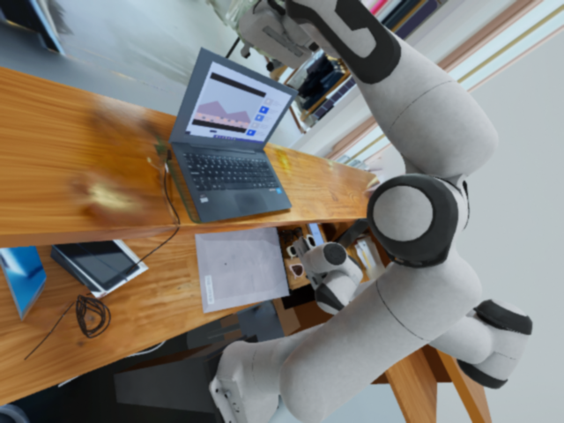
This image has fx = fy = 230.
Between the spot at pixel column 241, row 171 and the spot at pixel column 369, row 65, the one more in the foreground is the spot at pixel column 369, row 65.
Between the spot at pixel column 261, row 162 and the gray laptop at column 243, row 181, the one more in the foreground is the gray laptop at column 243, row 181.
Between the spot at pixel column 275, row 336 and the spot at pixel column 451, row 351, the one more in the foreground is the spot at pixel column 451, row 351.
